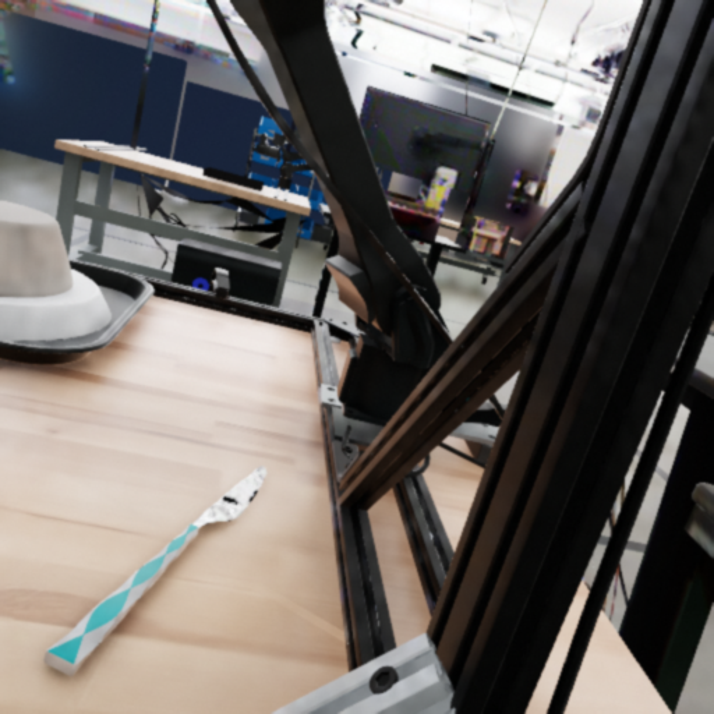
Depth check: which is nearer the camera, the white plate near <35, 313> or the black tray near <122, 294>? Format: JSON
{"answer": "white plate"}
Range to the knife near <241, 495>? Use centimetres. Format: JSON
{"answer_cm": 44.6}
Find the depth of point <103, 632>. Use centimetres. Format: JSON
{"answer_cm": 29.5}
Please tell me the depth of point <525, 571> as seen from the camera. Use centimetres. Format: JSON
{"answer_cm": 17.1}
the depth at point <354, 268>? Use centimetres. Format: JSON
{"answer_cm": 49.1}
